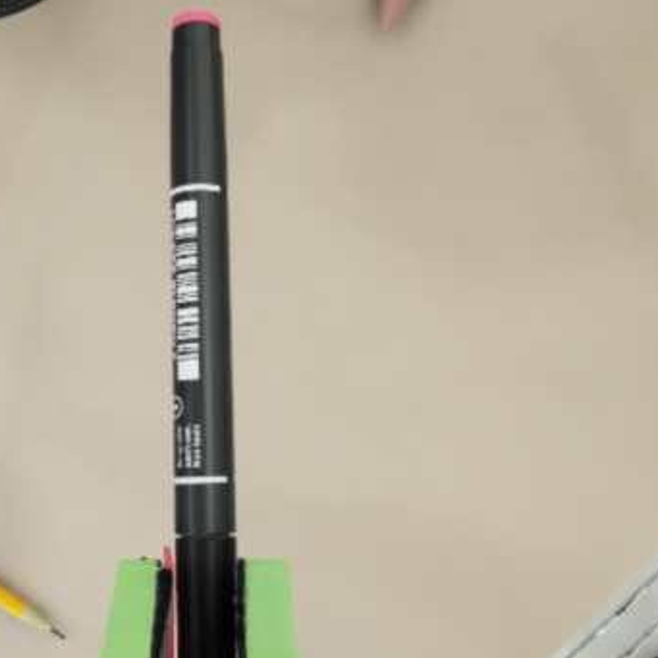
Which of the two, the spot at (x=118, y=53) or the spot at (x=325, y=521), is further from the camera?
The spot at (x=325, y=521)
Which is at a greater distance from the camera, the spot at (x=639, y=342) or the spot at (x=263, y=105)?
The spot at (x=639, y=342)
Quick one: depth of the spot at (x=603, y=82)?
30.8 centimeters
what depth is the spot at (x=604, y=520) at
40.7 centimeters
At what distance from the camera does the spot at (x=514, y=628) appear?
43.9 centimeters
